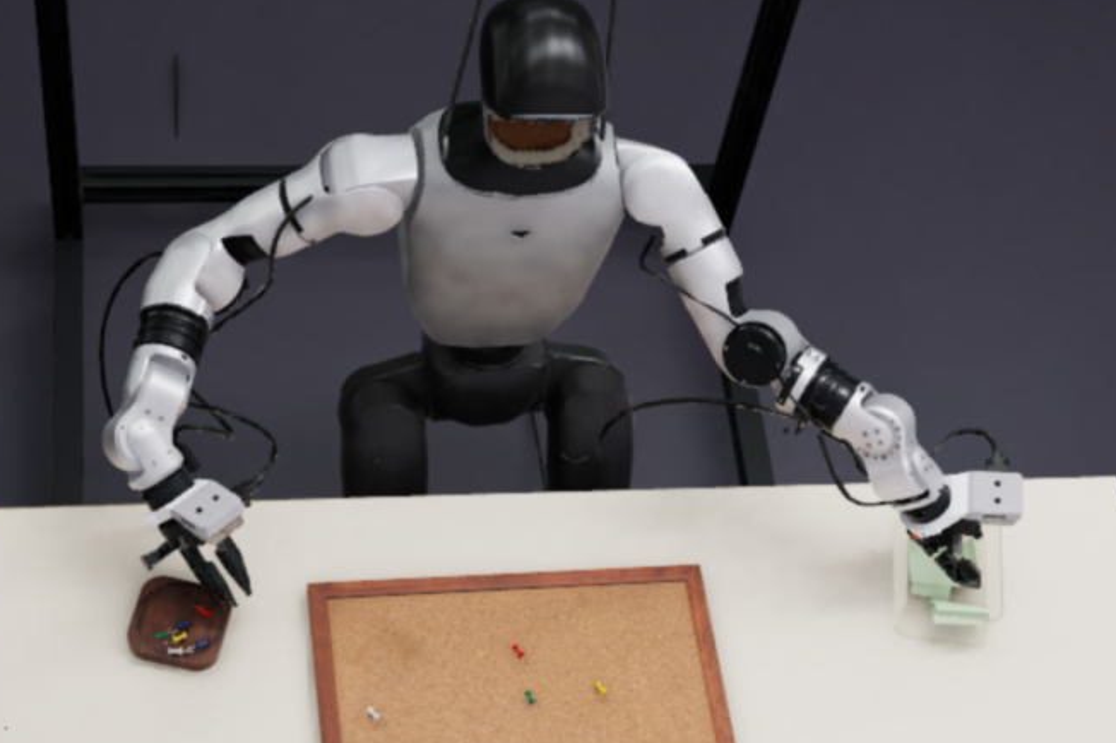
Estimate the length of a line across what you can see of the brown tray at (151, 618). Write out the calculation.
True span ≈ 9.1 cm
Opposite edges: (133, 613), (225, 633)
Apparent span = √((225 − 133)² + (633 − 613)²) = 94 px
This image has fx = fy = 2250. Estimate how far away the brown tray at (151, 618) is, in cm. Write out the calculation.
Distance = focal length × true span / apparent span = 2250 × 9.1 / 94 = 217.8 cm
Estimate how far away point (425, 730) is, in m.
2.15
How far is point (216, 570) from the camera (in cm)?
214.6
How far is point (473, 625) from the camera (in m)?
2.22
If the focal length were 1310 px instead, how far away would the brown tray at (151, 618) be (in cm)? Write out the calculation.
Distance = focal length × true span / apparent span = 1310 × 9.1 / 94 = 126.8 cm
